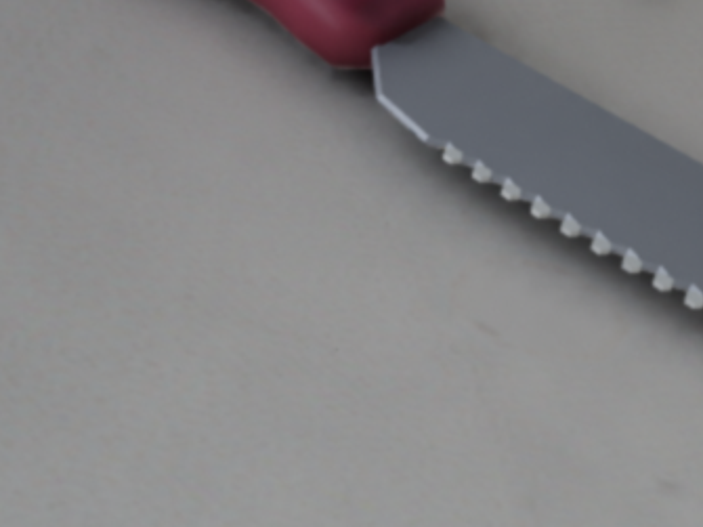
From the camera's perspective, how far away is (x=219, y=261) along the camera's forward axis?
0.955 feet

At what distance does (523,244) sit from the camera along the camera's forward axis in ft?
0.99

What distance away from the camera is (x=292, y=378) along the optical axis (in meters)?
0.28

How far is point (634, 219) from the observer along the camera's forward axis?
0.985 ft

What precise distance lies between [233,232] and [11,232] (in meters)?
0.02

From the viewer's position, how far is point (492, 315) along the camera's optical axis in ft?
0.96

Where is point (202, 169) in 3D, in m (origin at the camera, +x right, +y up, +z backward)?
(-0.013, 0.008, -0.301)

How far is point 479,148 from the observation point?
0.996 feet

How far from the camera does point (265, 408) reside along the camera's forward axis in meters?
0.28

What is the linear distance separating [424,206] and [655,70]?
1.48 inches

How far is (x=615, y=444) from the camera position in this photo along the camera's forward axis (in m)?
0.28

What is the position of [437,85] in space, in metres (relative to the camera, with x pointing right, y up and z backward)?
(0.008, 0.016, -0.310)

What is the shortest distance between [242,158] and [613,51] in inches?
1.82

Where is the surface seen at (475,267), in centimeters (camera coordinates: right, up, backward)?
(1.1, 0.0, -29.8)

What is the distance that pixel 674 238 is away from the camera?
29.9 cm
